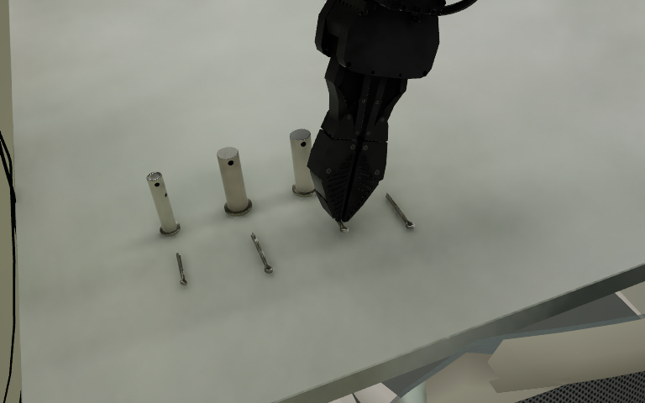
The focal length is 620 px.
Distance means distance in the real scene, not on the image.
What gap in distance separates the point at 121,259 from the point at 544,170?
0.408 meters

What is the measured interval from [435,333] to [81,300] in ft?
0.950

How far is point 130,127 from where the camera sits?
71.8 centimetres

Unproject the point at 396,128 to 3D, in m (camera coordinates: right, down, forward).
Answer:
(0.081, -0.080, 0.681)

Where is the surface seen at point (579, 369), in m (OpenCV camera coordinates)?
(0.118, 0.077, 0.285)

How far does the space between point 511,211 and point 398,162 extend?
126 mm

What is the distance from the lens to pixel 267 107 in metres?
0.731

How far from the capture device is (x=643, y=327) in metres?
0.288

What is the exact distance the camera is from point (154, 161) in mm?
663

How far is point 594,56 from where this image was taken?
2.534 feet

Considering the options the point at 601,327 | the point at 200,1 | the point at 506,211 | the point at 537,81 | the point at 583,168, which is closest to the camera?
the point at 601,327

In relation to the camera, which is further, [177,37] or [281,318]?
[177,37]

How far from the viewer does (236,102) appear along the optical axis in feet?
2.445

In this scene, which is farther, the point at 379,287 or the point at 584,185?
the point at 584,185

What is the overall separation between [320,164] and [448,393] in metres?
0.225

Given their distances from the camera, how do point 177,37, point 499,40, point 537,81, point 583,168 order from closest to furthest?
point 583,168 → point 537,81 → point 499,40 → point 177,37

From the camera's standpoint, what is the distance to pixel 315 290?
0.510m

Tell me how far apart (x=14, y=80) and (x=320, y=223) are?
1.681 ft

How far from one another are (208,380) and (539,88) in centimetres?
50.5

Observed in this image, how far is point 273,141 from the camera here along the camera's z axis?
0.677 m

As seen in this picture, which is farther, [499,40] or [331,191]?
[499,40]

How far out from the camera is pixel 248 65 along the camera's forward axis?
0.813 m

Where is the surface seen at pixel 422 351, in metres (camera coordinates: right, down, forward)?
(0.075, 0.112, 0.464)
